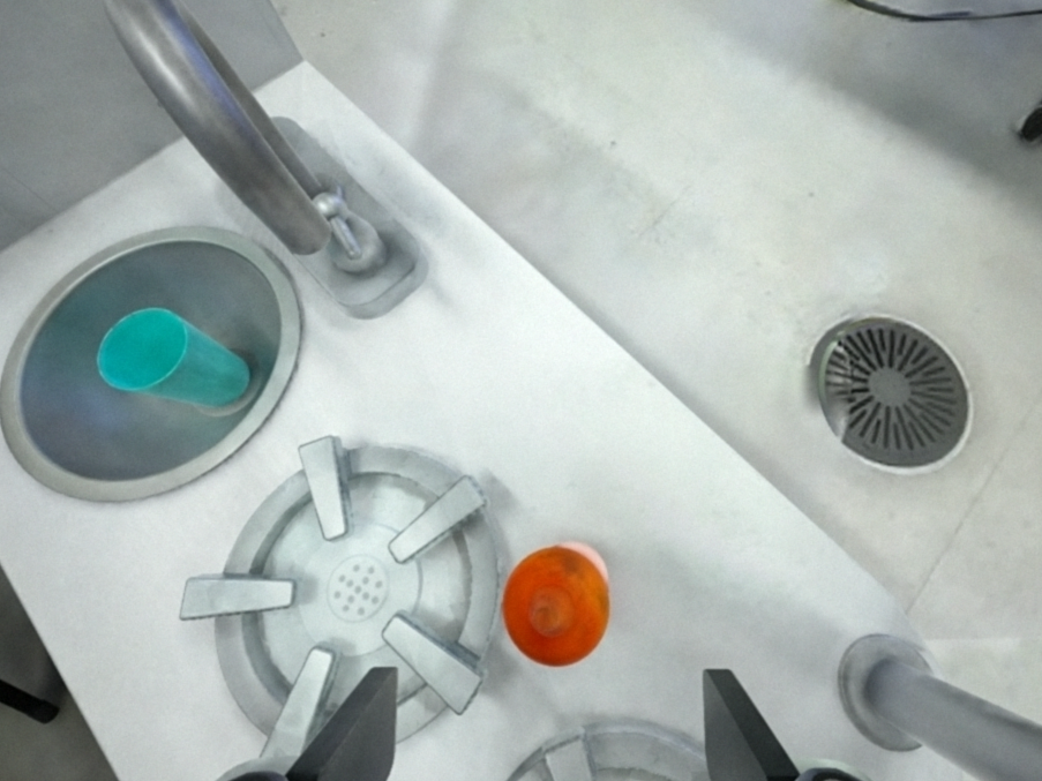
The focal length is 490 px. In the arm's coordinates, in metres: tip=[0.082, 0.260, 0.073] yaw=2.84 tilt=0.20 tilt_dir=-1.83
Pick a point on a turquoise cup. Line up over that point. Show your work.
Turquoise cup: at (188, 358)
Spot straight below the gripper: (557, 662)
Error right in the picture ≈ -0.210 m
Error up in the picture ≈ 0.129 m
Picture right, in the arm's axes = (cos(yaw), sin(yaw)) = (cos(2.84), sin(2.84)) = (-0.955, 0.297)
Picture up, in the arm's axes = (-sin(yaw), cos(yaw)) = (-0.297, -0.955)
Move = error right · picture right + error up · picture up = -0.210 · (-0.955, 0.297) + 0.129 · (-0.297, -0.955) = (0.162, -0.186) m
Target = tip + move = (0.082, 0.260) + (0.162, -0.186) = (0.244, 0.074) m
Length of the move = √(0.162² + (-0.186)²) = 0.247 m
Lined up before the move (within 0.02 m)? 0.247 ≥ 0.02, so no
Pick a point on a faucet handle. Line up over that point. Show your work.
Faucet handle: at (357, 234)
Spot straight below the gripper: (557, 662)
Error right in the picture ≈ -0.106 m
Error up in the picture ≈ 0.182 m
Picture right, in the arm's axes = (cos(yaw), sin(yaw)) = (cos(2.84), sin(2.84)) = (-0.955, 0.297)
Picture up, in the arm's axes = (-sin(yaw), cos(yaw)) = (-0.297, -0.955)
Move = error right · picture right + error up · picture up = -0.106 · (-0.955, 0.297) + 0.182 · (-0.297, -0.955) = (0.047, -0.205) m
Target = tip + move = (0.082, 0.260) + (0.047, -0.205) = (0.129, 0.055) m
Length of the move = √(0.047² + (-0.205)²) = 0.210 m
Lined up before the move (within 0.02 m)? 0.210 ≥ 0.02, so no
